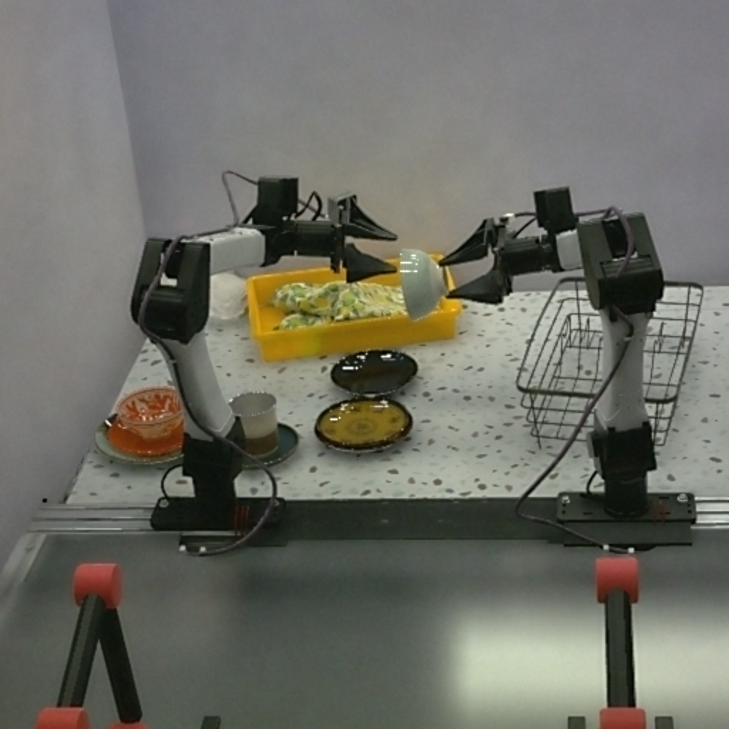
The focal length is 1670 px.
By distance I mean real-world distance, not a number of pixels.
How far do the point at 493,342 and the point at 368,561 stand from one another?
68.5 centimetres

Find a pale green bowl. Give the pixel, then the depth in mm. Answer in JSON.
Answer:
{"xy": [416, 286], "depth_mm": 2514}

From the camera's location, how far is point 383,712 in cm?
208.6

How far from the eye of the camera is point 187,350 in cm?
231.9

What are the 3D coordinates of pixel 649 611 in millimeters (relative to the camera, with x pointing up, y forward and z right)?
(-329, 2219, 380)

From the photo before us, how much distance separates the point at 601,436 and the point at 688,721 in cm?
48.9

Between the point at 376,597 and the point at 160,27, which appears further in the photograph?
the point at 160,27

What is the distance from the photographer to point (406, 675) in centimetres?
214.6

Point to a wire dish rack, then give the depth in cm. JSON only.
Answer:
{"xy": [540, 390], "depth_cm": 254.2}

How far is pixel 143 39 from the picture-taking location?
299.2cm

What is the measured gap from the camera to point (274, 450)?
2.657 meters

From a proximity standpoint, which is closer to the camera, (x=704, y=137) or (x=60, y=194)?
(x=60, y=194)

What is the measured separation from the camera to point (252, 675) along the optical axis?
2174 mm

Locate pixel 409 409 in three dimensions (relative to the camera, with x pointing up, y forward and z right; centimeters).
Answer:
(-7.4, 276.1, 7.4)

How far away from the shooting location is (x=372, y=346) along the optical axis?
295.5 centimetres

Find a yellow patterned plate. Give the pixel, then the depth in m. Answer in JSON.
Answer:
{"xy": [355, 429], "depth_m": 2.695}

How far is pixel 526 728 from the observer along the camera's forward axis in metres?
2.037

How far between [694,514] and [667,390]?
344 millimetres

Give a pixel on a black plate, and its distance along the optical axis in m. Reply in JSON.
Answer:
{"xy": [379, 375], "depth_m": 2.863}

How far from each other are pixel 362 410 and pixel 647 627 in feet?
2.363

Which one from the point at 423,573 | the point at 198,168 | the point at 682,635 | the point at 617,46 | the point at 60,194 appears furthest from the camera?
the point at 198,168
